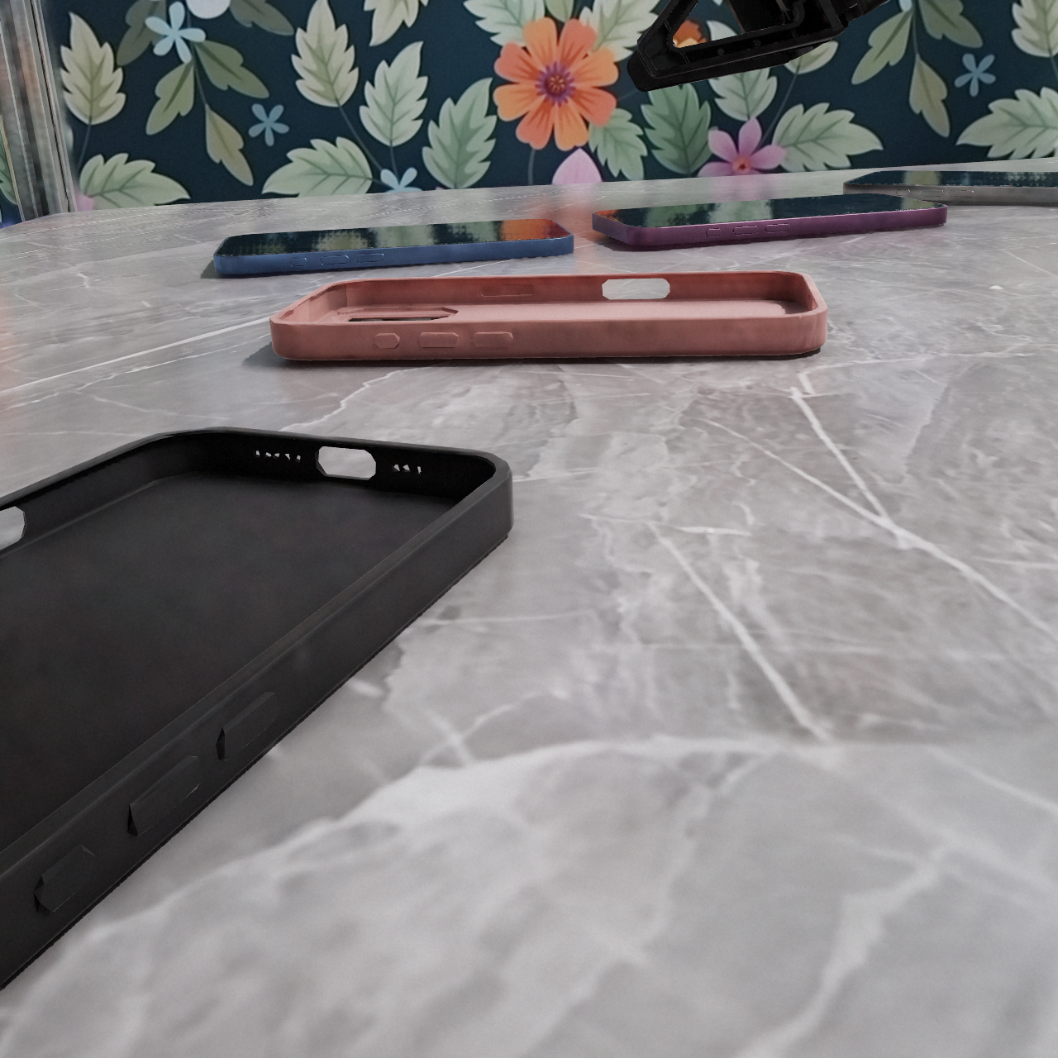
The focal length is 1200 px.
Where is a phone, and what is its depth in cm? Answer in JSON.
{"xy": [872, 205], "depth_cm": 53.6}
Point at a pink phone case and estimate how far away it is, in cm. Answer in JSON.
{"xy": [800, 325], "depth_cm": 30.3}
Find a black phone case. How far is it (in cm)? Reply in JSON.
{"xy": [132, 688], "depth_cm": 14.9}
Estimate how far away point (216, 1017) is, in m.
0.098
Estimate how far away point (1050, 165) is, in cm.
75.1
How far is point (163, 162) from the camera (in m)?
0.865
